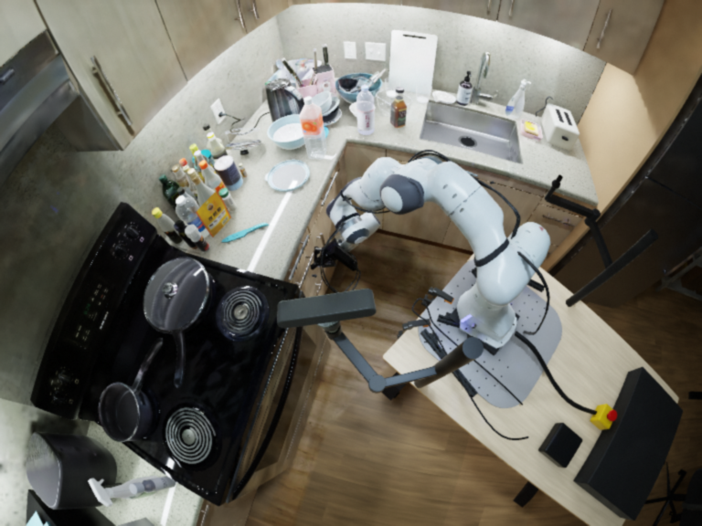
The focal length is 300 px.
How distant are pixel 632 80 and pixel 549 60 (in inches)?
19.16

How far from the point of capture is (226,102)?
127.8 centimetres

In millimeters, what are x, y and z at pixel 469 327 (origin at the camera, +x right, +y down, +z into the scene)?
(382, 208, 919)

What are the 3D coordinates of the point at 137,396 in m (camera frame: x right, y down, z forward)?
(-0.665, 0.417, 0.721)

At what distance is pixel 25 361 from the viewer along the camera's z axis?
1.685 ft

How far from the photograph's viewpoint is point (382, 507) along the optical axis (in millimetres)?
1295

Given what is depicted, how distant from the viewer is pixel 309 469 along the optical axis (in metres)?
1.422

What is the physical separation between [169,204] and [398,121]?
1.111 m

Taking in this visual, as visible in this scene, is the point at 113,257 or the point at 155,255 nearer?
the point at 113,257

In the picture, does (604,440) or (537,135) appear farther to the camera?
(537,135)

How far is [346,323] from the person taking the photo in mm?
1831

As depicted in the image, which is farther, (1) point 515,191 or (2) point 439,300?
(1) point 515,191

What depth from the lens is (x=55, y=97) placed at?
274 millimetres

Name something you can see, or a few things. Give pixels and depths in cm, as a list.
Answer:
- oven door (271, 453): 101.9 cm
- saucepan (118, 403): 76.2 cm
- glass lid (167, 298): 85.3 cm
- white toaster (557, 116): 125.3 cm
- robot control box (641, 447): 56.6 cm
- light blue bowl (284, 121): 135.8 cm

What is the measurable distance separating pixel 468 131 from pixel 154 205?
169.1 cm

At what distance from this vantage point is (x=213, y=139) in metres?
1.100

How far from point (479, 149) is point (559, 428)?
1427 mm

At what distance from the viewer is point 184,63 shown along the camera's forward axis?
0.659m
